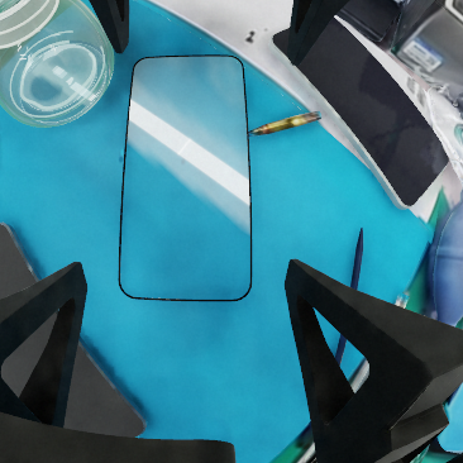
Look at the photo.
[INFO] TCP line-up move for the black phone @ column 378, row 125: Right: 12.7 centimetres, up: 4.5 centimetres
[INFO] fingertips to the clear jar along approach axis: 5.1 centimetres
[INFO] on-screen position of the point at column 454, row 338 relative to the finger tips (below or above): Below
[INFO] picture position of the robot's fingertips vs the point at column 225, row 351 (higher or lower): Higher
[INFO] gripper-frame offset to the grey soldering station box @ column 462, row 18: Right: 18.7 centimetres, up: 13.2 centimetres, forward: 6.8 centimetres
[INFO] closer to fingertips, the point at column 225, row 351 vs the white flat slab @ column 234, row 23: The point at column 225, row 351
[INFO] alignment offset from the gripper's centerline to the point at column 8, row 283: Left: 10.2 centimetres, down: 3.3 centimetres
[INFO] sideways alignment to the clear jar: Left: 6.4 centimetres
